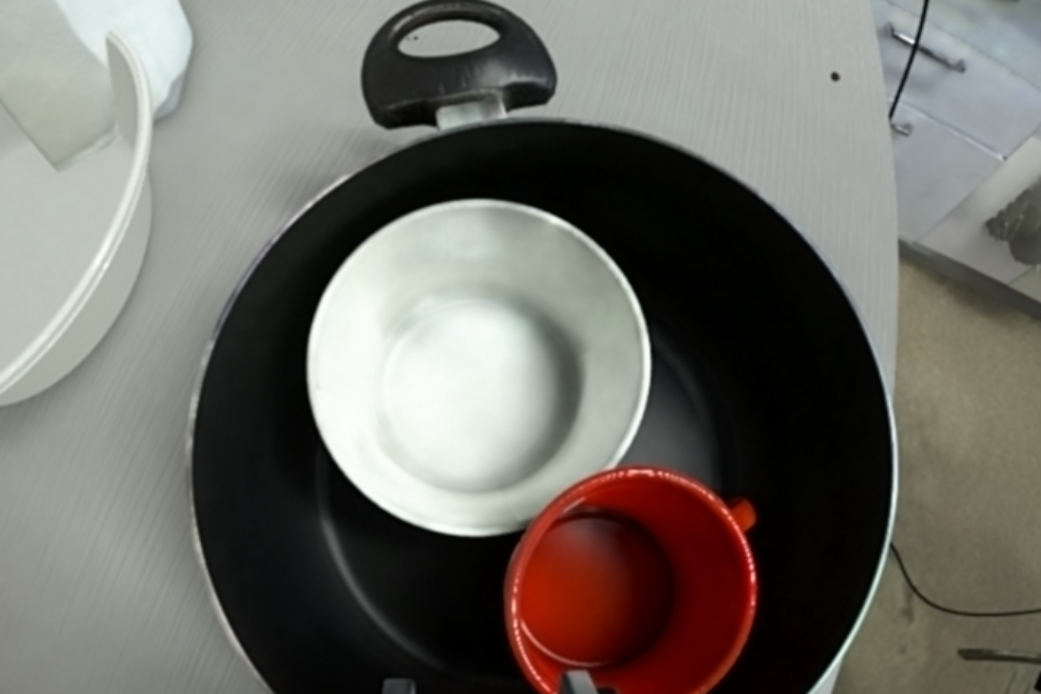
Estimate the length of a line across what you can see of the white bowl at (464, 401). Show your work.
Actual size ≈ 13.2 cm
Edge pixels: (336, 462), (615, 264)
Apparent size = sqrt((615 - 336)^2 + (462 - 264)^2) = 342 px
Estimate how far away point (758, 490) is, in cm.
25.0
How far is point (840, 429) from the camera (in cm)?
20.2
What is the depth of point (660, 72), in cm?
37.2
